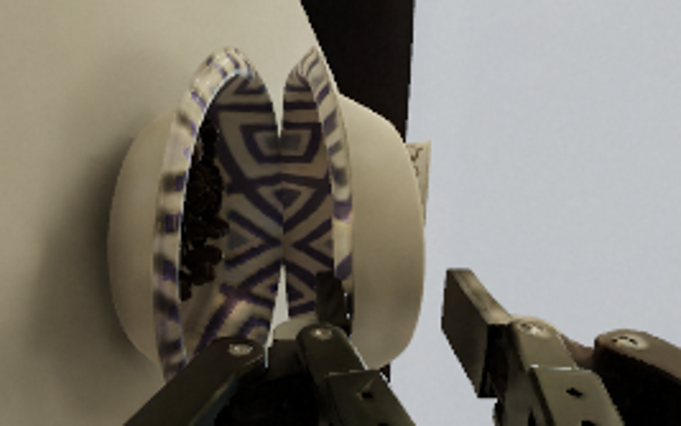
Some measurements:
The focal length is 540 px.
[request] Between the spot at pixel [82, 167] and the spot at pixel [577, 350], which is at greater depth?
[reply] spot at pixel [82, 167]
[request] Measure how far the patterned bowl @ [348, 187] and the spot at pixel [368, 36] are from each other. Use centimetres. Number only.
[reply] 121.1
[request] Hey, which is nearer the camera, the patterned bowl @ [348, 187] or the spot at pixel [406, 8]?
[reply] patterned bowl @ [348, 187]
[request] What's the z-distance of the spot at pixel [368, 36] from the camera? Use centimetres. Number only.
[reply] 130.3
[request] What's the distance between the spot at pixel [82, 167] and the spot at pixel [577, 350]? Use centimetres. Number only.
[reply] 15.0
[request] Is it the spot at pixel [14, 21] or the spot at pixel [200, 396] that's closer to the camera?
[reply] spot at pixel [200, 396]
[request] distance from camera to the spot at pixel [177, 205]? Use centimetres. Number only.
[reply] 15.4
